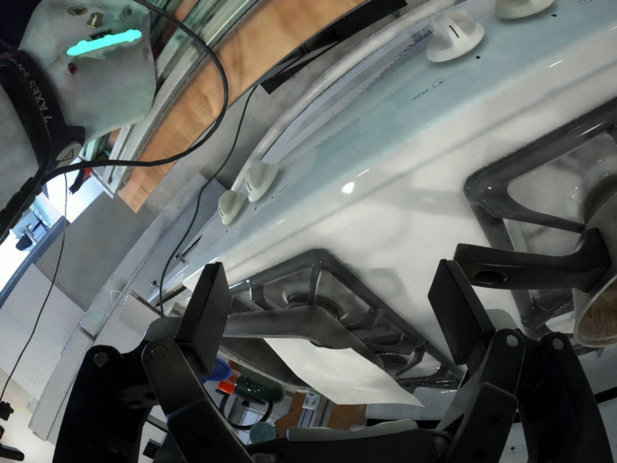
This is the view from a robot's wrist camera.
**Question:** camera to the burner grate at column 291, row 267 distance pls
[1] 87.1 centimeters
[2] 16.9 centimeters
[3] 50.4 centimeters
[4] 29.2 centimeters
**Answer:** 4

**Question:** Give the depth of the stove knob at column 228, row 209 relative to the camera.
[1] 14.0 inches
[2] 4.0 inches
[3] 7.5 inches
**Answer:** 1

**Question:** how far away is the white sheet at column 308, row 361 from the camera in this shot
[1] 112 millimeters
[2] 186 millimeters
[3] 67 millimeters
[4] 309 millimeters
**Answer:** 4

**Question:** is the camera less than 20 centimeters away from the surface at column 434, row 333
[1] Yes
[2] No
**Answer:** 2

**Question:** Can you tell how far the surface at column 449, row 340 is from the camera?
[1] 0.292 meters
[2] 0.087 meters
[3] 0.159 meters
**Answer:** 2

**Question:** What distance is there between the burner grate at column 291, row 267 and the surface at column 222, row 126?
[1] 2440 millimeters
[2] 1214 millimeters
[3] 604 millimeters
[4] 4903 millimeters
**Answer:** 2

